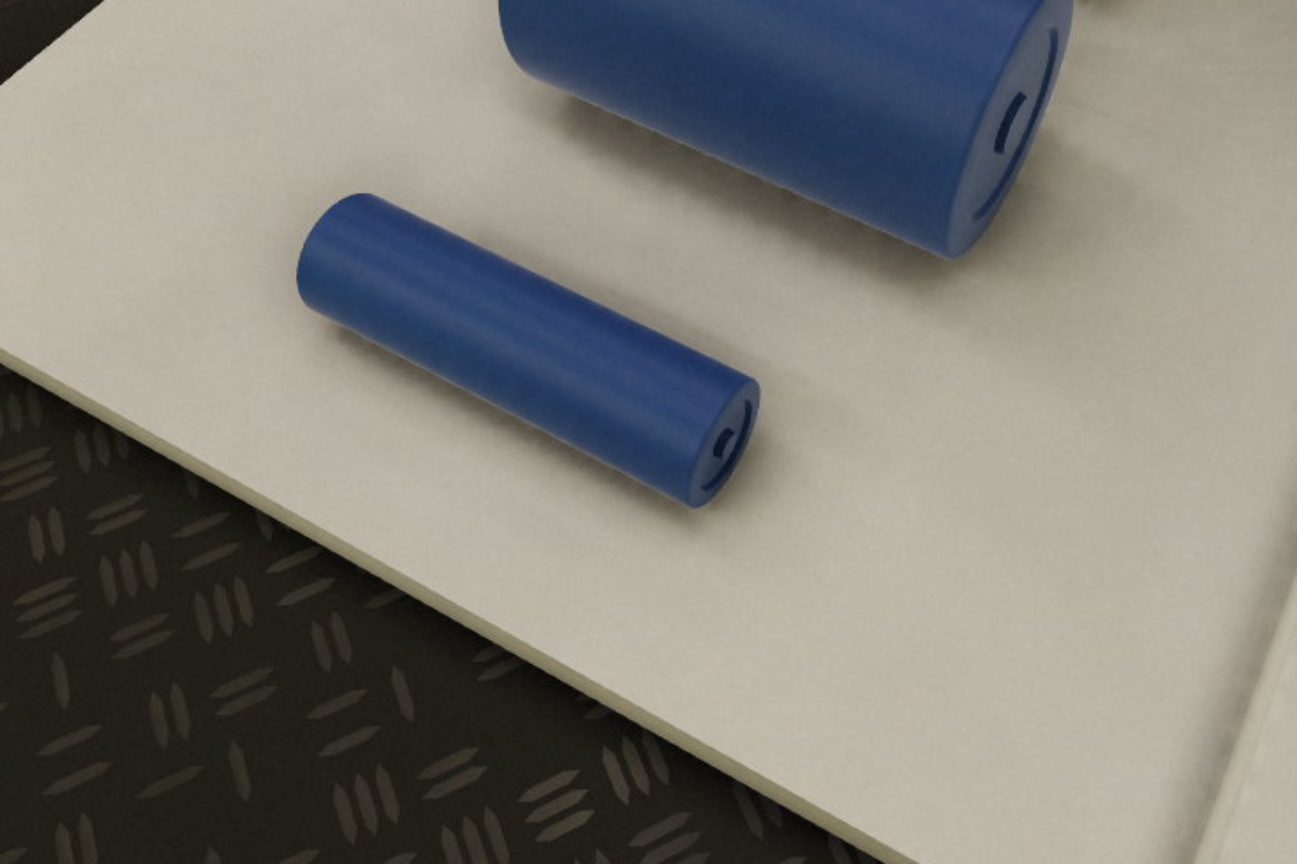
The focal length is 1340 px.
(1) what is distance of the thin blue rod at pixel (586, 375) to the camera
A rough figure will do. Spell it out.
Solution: Thirteen centimetres
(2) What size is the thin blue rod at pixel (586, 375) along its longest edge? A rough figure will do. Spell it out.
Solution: Five centimetres
